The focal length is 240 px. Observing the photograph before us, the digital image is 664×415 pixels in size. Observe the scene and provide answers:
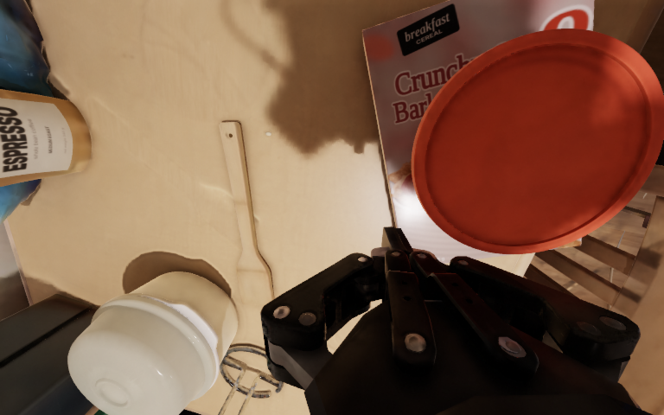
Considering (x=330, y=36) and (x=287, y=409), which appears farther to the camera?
(x=287, y=409)

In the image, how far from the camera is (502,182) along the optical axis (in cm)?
18.2

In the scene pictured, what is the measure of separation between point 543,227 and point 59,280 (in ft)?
2.59

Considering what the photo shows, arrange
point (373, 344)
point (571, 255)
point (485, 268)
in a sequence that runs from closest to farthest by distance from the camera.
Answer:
point (373, 344), point (485, 268), point (571, 255)

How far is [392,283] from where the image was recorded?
9.1 centimetres

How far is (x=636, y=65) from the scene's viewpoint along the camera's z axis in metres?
0.15

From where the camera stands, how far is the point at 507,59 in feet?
0.52

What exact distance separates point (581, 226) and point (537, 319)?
0.14 meters

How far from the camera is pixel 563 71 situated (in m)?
0.16

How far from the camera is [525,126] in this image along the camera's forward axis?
0.17 meters

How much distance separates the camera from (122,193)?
1.284ft

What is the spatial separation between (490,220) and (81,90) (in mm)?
546

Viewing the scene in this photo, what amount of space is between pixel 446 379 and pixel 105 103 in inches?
19.60

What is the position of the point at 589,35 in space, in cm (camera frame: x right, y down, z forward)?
(15.8, -10.6, 14.7)

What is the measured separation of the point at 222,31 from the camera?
29.3cm

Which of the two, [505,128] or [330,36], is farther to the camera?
[330,36]

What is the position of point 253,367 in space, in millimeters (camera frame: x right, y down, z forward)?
(-156, 319, 474)
